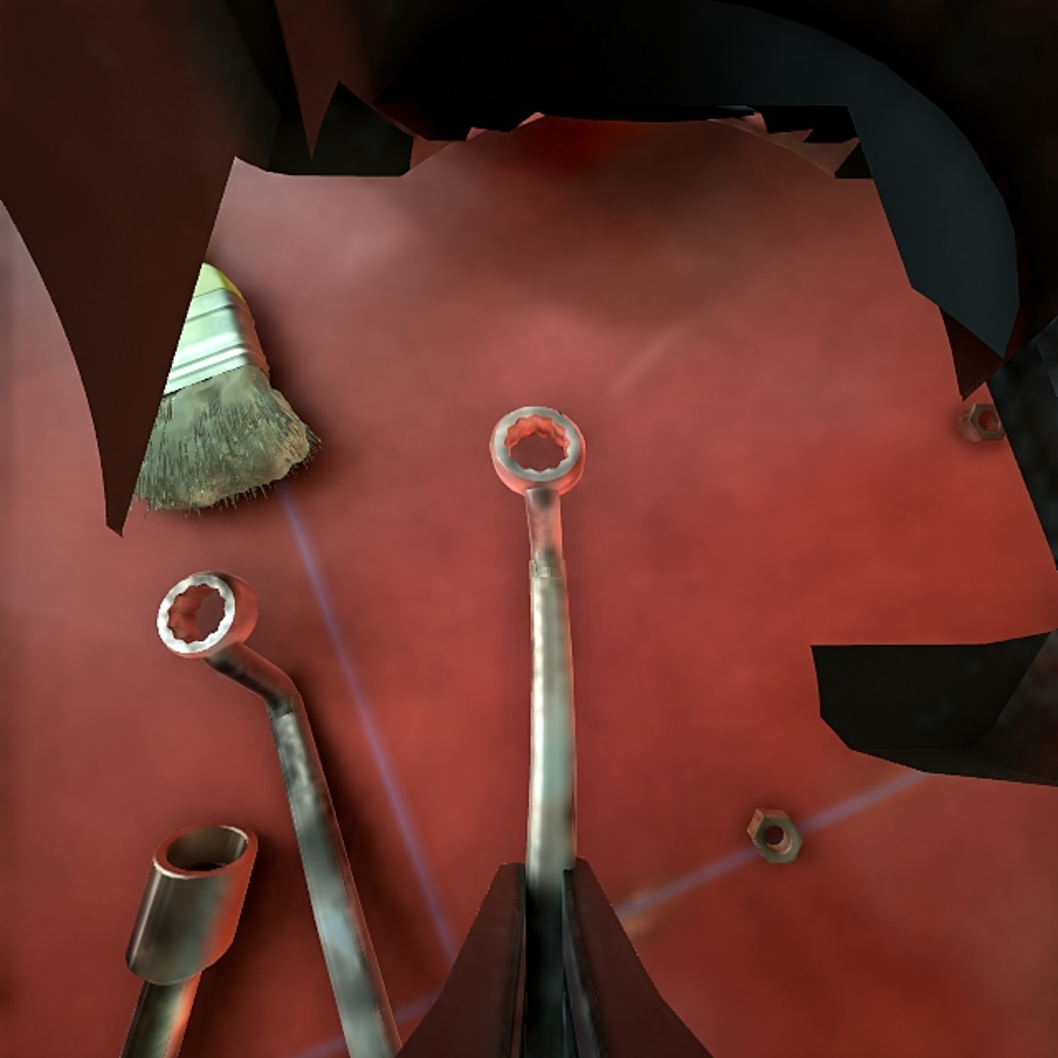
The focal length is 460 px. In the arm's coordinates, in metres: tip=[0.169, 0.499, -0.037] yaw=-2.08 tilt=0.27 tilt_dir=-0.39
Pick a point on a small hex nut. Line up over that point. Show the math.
Small hex nut: pixel (789, 850)
Going straight down, the gripper lands at: (542, 807)
Offset right in the image ≈ 0.060 m
Offset up in the image ≈ -0.007 m
Image right, in the arm's axes = (cos(yaw), sin(yaw)) = (cos(-2.08), sin(-2.08)) = (-0.487, -0.873)
Image up, in the arm's axes = (-sin(yaw), cos(yaw)) = (0.873, -0.487)
Move = offset right · image right + offset up · image up = 0.060 · (-0.487, -0.873) + (-0.007) · (0.873, -0.487) = (-0.035, -0.049) m
Target = tip + move = (0.169, 0.499) + (-0.035, -0.049) = (0.134, 0.450) m
Distance to move = √((-0.035)² + (-0.049)²) = 0.060 m
Lined up to begin with (within 0.02 m)? 0.060 ≥ 0.02, so no
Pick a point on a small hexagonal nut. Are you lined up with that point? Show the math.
Small hexagonal nut: pixel (981, 437)
Going straight down, the gripper lands at: (542, 807)
Offset right in the image ≈ 0.118 m
Offset up in the image ≈ 0.096 m
Image right, in the arm's axes = (cos(yaw), sin(yaw)) = (cos(-2.08), sin(-2.08)) = (-0.487, -0.873)
Image up, in the arm's axes = (-sin(yaw), cos(yaw)) = (0.873, -0.487)
Move = offset right · image right + offset up · image up = 0.118 · (-0.487, -0.873) + 0.096 · (0.873, -0.487) = (0.026, -0.150) m
Target = tip + move = (0.169, 0.499) + (0.026, -0.150) = (0.195, 0.349) m
Distance to move = √(0.026² + (-0.150)²) = 0.152 m
Lined up (within 0.02 m)? 0.152 ≥ 0.02, so no
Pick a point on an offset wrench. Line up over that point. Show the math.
Offset wrench: pixel (366, 1004)
Going straight down, the gripper lands at: (542, 807)
Offset right in the image ≈ -0.038 m
Offset up in the image ≈ -0.034 m
Image right, in the arm's axes = (cos(yaw), sin(yaw)) = (cos(-2.08), sin(-2.08)) = (-0.487, -0.873)
Image up, in the arm's axes = (-sin(yaw), cos(yaw)) = (0.873, -0.487)
Move = offset right · image right + offset up · image up = -0.038 · (-0.487, -0.873) + (-0.034) · (0.873, -0.487) = (-0.011, 0.050) m
Target = tip + move = (0.169, 0.499) + (-0.011, 0.050) = (0.158, 0.549) m
Distance to move = √((-0.011)² + 0.050²) = 0.051 m
Lined up to begin with (within 0.02 m)? 0.051 ≥ 0.02, so no
